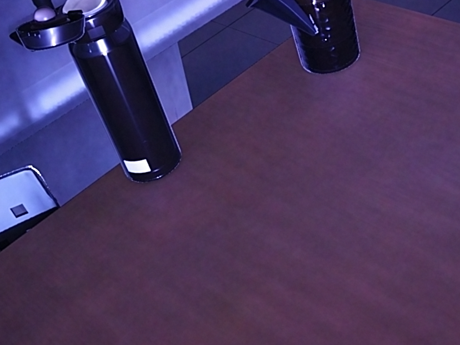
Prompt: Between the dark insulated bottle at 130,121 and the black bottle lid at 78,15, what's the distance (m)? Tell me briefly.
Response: ~0.130 meters

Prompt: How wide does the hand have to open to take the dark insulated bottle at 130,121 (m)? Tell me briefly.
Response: Just about 0.064 meters.

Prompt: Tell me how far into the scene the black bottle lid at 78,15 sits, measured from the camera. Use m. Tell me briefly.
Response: Maybe 0.700 meters.

